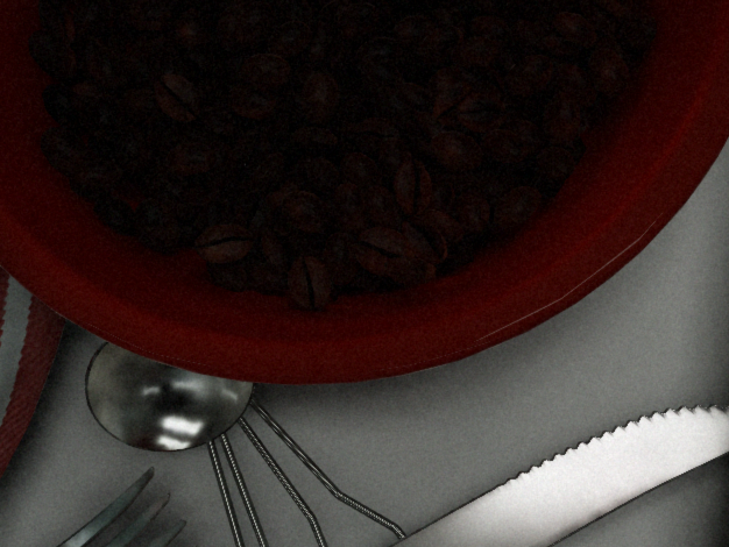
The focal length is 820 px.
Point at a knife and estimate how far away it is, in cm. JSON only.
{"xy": [522, 504], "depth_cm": 17.4}
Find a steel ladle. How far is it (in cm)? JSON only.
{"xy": [126, 385], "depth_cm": 18.0}
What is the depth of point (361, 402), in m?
0.188
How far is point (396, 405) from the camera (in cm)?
18.7
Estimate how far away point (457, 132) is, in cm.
17.0
